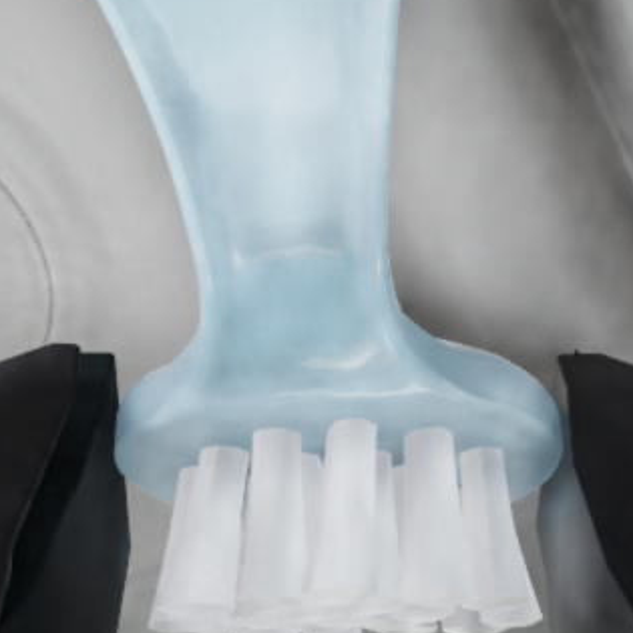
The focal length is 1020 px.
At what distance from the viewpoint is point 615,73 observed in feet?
0.32

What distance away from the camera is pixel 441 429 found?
0.281 feet

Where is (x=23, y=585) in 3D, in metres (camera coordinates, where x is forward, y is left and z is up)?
(0.070, 0.019, -0.018)

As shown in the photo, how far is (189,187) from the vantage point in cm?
7.8

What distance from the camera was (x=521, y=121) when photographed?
0.339ft

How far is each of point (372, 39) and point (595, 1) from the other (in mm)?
32

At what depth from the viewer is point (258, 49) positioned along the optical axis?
0.07 metres

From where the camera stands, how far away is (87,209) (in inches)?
4.49

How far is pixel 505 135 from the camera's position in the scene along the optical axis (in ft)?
0.34

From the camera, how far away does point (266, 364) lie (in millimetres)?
79

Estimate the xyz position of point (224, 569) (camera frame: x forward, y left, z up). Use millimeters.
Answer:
(84, 7, -20)

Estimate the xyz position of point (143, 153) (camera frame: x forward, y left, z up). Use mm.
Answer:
(108, 18, 18)

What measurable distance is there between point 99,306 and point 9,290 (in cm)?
1.1

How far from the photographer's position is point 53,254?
119 millimetres

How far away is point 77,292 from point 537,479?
5.8 centimetres
